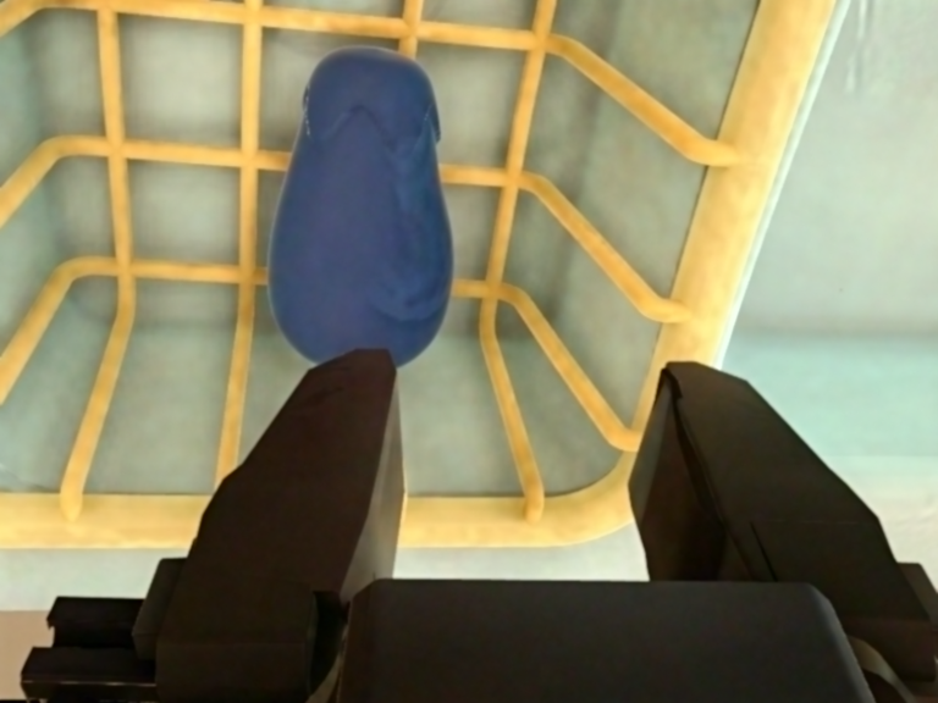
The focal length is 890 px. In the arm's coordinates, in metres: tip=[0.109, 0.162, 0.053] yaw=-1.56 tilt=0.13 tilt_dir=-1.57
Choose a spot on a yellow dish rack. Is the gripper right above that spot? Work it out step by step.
Yellow dish rack: pixel (762, 122)
Where the gripper would land: (457, 200)
Offset right in the picture ≈ 0.035 m
Offset up in the picture ≈ 0.037 m
Picture right, in the arm's axes = (cos(yaw), sin(yaw)) = (cos(-1.56), sin(-1.56)) = (0.011, -1.000)
Picture up, in the arm's axes = (-sin(yaw), cos(yaw)) = (1.000, 0.011)
Move = offset right * picture right + offset up * picture up = 0.035 * (0.011, -1.000) + 0.037 * (1.000, 0.011) = (0.037, -0.035) m
New position = tip + move = (0.109, 0.162) + (0.037, -0.035) = (0.146, 0.127) m
Distance to move = sqrt(0.037^2 + (-0.035)^2) = 0.051 m
Lined up (within 0.02 m)? 0.051 >= 0.02, so no
